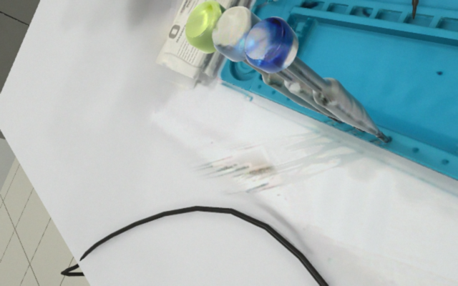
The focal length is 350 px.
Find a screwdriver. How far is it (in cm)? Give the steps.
Position in the image: (227, 44)
Opposite edges: (224, 56), (244, 6)
Apparent span = √((244 - 224)² + (56 - 6)²) = 54 px
Real span ≈ 1.7 cm
Distance = focal length · real span / apparent span = 350 · 1.7 / 54 = 11.0 cm
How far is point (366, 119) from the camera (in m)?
0.16
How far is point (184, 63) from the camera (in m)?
0.33
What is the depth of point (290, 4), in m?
0.28
